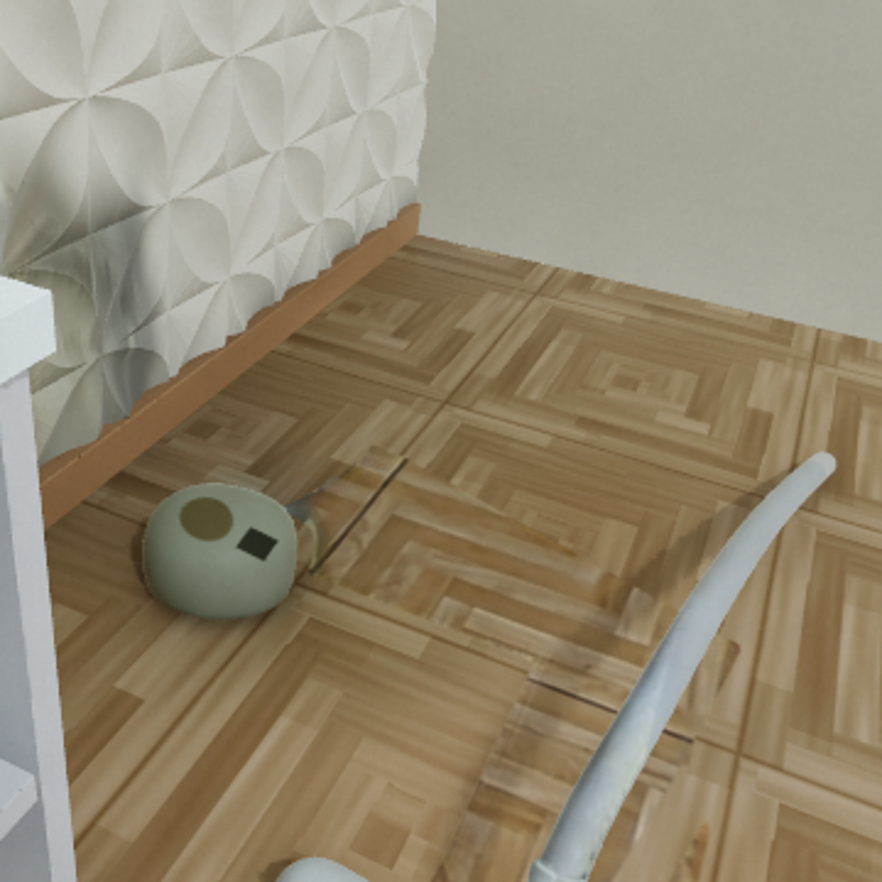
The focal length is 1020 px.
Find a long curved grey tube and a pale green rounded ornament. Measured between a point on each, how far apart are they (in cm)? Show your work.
Long curved grey tube: at (765, 520), depth ≈ 100.3 cm
Pale green rounded ornament: at (246, 569), depth ≈ 99.4 cm
Offset in the image plane ≈ 51.3 cm
Depth offset = 100.3 − 99.4 = 0.9 cm
Straight-line distance = √(offset in the image plane² + depth offset²) = √(51.3² + 0.9²) = 51.3 cm
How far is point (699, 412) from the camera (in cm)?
144.5
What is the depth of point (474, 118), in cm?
182.6
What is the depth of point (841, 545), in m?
1.20
